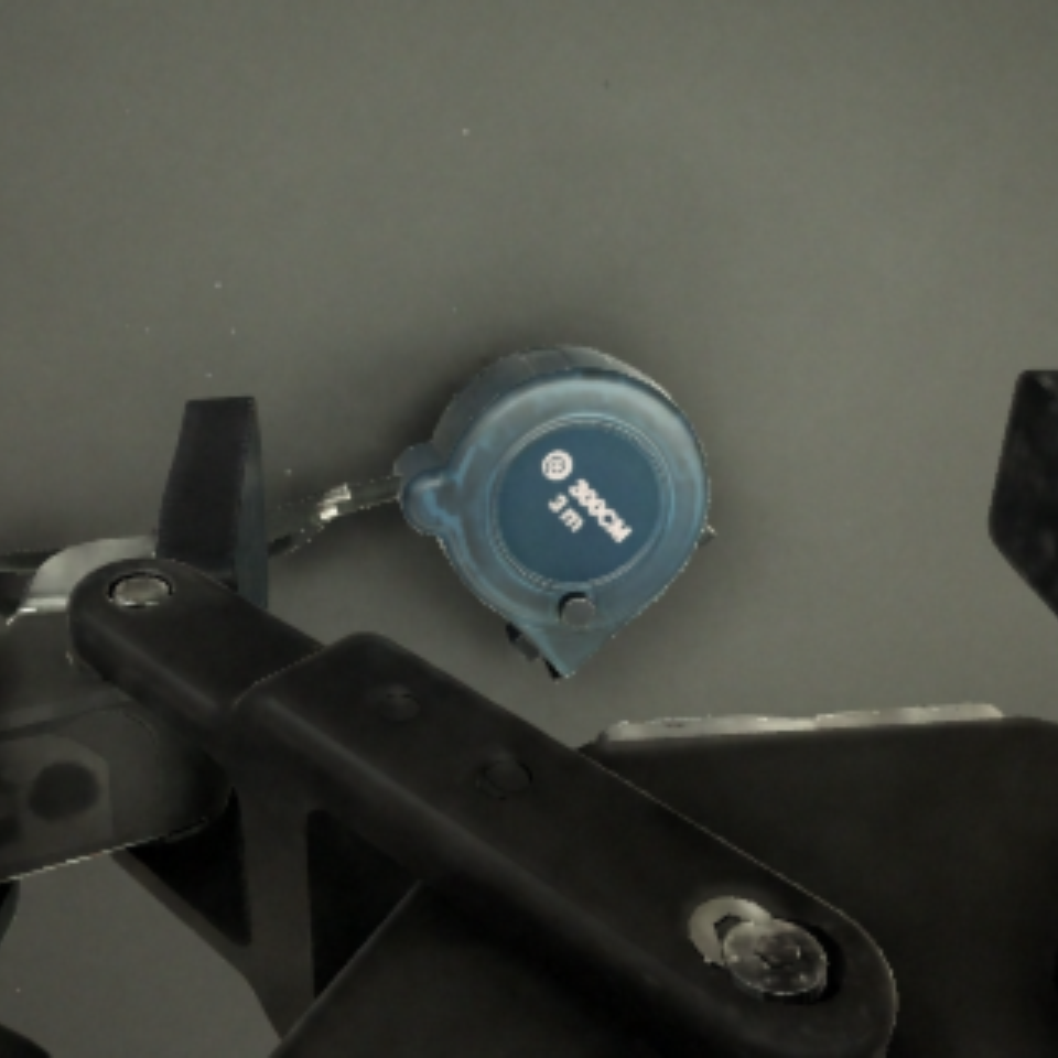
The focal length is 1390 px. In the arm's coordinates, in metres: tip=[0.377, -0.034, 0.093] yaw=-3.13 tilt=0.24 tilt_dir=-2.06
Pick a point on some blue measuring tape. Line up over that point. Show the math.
Blue measuring tape: pixel (527, 447)
Where the gripper would land: (403, 271)
Error right in the image ≈ 0.019 m
Error up in the image ≈ -0.034 m
Image right, in the arm's axes = (cos(yaw), sin(yaw)) = (cos(-3.13), sin(-3.13)) = (-1.000, -0.012)
Image up, in the arm's axes = (-sin(yaw), cos(yaw)) = (0.012, -1.000)
Move = error right * image right + error up * image up = 0.019 * (-1.000, -0.012) + (-0.034) * (0.012, -1.000) = (-0.019, 0.034) m
Goal = tip + move = (0.377, -0.034) + (-0.019, 0.034) = (0.358, 0.000) m
Distance to move = sqrt((-0.019)^2 + 0.034^2) = 0.039 m
Lined up before the move (within 0.02 m)? 0.039 >= 0.02, so no
